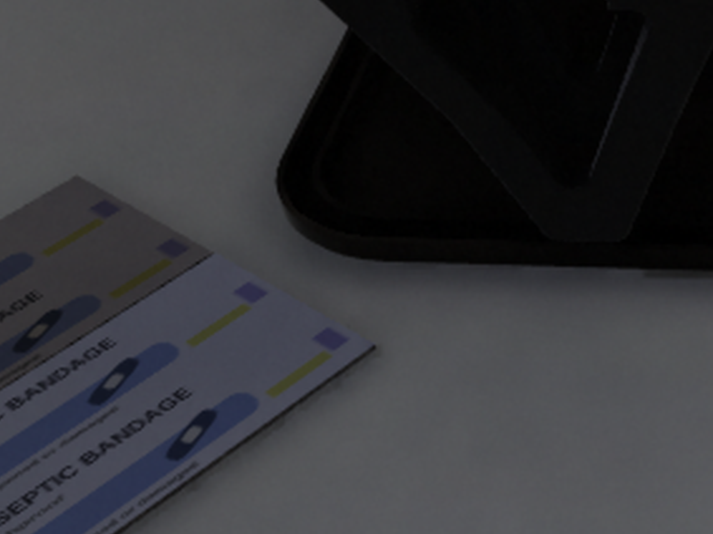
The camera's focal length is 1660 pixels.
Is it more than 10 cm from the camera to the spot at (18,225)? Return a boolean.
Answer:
true
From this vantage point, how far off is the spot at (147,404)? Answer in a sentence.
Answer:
The spot at (147,404) sits 29.9 cm from the camera.
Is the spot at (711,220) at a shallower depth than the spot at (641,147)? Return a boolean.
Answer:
false
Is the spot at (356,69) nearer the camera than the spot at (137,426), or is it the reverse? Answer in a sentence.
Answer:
In the comparison between the spot at (356,69) and the spot at (137,426), the closer to the camera is the spot at (137,426).
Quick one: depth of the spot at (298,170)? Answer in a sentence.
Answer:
By my estimate, the spot at (298,170) is 35.1 cm from the camera.
